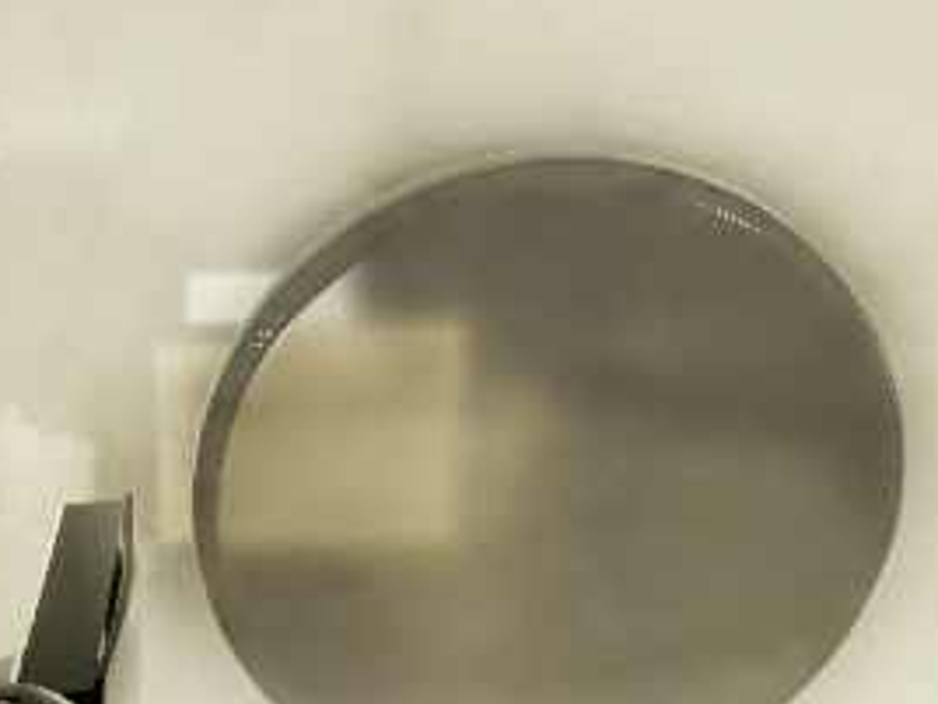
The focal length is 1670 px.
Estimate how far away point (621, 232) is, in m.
0.155
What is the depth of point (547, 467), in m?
0.164
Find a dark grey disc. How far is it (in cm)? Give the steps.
Location: (407, 509)
Edges: (192, 476), (905, 476)
Span in the image = 905 - 192 = 713 px
Real span ≈ 7.1 cm
Distance from the camera = focal length × real span / span in the image = 1670 × 7.1 / 713 = 16.6 cm
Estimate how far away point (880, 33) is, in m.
0.156
